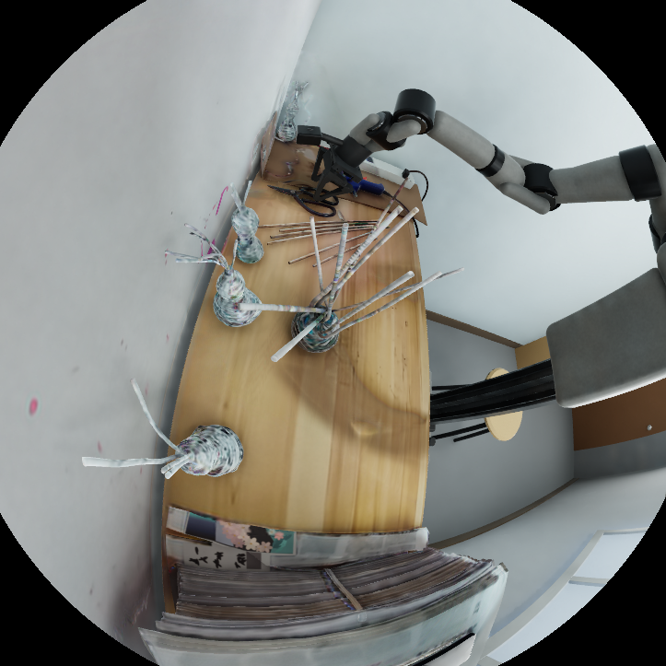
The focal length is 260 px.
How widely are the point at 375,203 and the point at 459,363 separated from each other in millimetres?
1267

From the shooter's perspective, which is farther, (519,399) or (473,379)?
(473,379)

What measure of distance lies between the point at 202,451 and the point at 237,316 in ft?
0.555

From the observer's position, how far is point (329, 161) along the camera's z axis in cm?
39.5

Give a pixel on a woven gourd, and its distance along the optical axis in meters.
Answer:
(222, 305), 0.299 meters

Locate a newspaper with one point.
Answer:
[314, 556]

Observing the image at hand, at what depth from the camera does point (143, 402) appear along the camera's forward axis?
0.497ft

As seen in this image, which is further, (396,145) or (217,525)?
(396,145)

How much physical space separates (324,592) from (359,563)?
3.86 inches

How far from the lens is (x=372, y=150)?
37.9 centimetres

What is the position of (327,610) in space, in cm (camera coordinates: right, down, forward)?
(-0.4, 29.4, 16.1)

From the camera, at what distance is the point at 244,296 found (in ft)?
1.000

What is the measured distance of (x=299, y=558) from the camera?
0.257 meters

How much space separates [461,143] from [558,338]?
1.270 ft

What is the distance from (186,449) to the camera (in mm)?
182

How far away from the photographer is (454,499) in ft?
3.793

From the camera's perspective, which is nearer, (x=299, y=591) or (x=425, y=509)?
(x=299, y=591)

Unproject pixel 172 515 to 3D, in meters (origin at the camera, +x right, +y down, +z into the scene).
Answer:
(-0.202, 0.233, 0.228)

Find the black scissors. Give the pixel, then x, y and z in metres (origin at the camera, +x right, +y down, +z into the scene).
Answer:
[294,192], at (-0.079, -0.288, 0.476)

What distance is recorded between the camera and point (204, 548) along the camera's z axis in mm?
224
